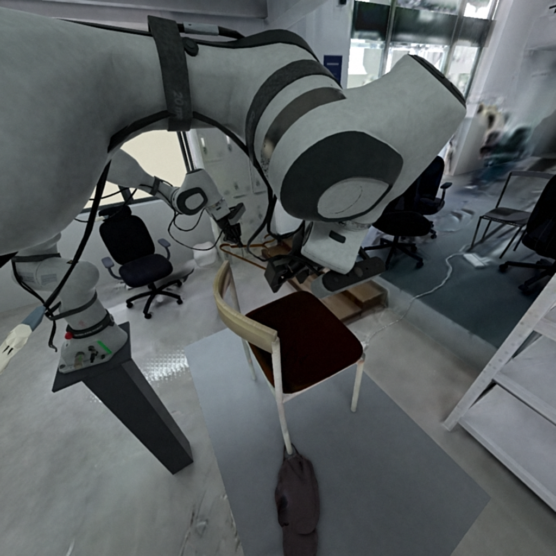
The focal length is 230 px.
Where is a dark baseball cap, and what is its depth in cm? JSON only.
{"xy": [293, 507], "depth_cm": 75.0}
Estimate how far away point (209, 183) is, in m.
0.865
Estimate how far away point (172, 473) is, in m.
1.435
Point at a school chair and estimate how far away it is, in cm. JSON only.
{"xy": [313, 344], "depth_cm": 79.1}
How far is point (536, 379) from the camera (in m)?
1.143
